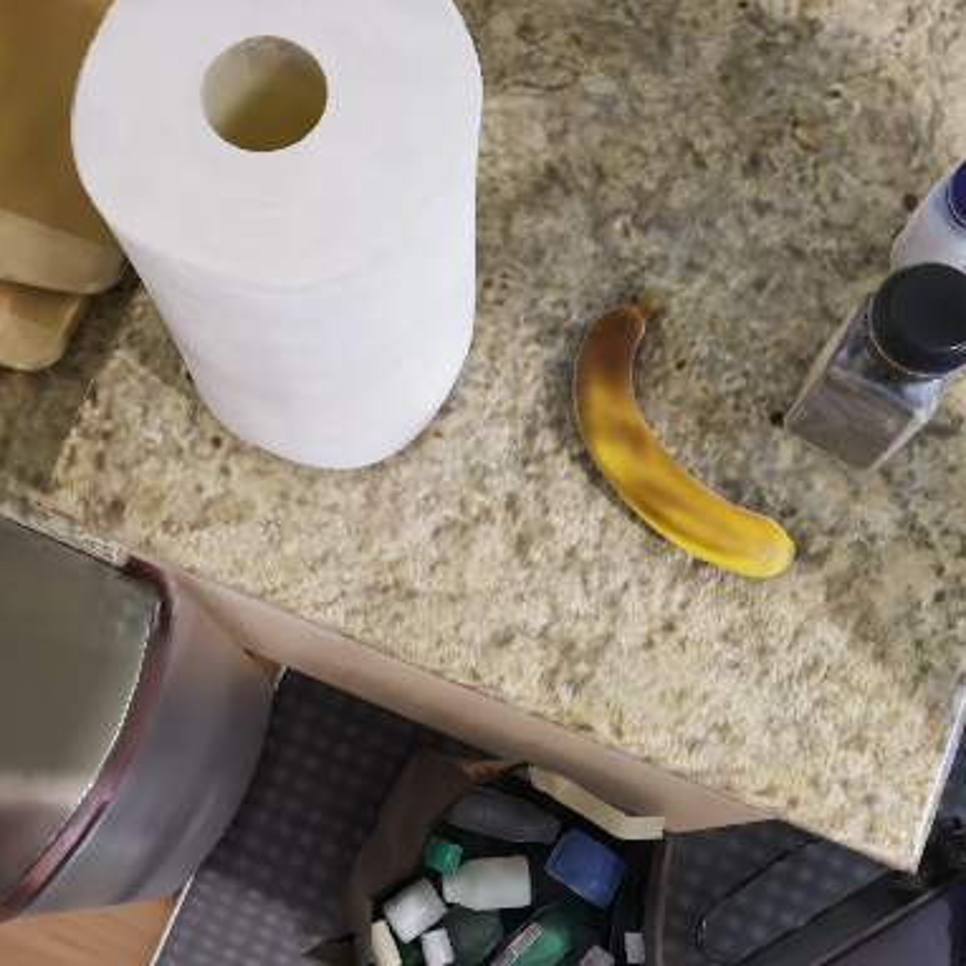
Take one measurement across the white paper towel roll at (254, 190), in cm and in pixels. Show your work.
Real span ≈ 15.1 cm
Endpoints: (83, 184), (474, 198)
Span in the image = sqrt((474 - 83)^2 + (198 - 184)^2) = 391 px
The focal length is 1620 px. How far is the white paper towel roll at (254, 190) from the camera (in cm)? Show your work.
Depth = focal length * real span / span in the image = 1620 * 15.1 / 391 = 62.6 cm
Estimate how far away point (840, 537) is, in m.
0.856
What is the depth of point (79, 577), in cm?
116.7
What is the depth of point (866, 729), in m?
0.830
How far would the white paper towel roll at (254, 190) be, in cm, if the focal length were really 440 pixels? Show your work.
Depth = focal length * real span / span in the image = 440 * 15.1 / 391 = 17.0 cm
